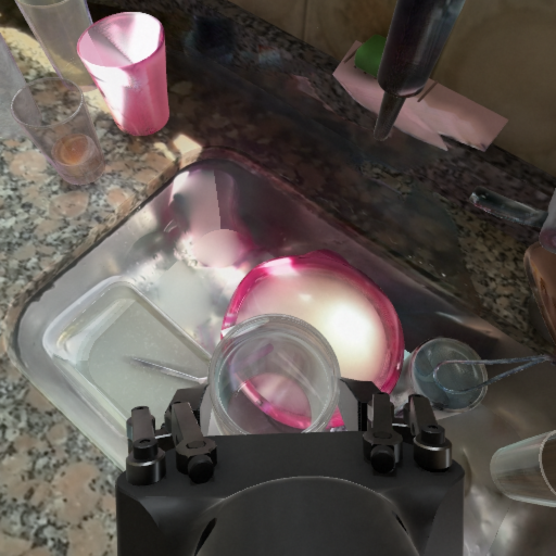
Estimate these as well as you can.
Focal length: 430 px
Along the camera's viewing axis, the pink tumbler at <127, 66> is 0.41 meters out.
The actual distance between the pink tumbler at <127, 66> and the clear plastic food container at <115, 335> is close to 0.30 meters.
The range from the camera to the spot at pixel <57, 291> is 0.46 meters.
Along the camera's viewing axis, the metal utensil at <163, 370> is 0.51 meters out.
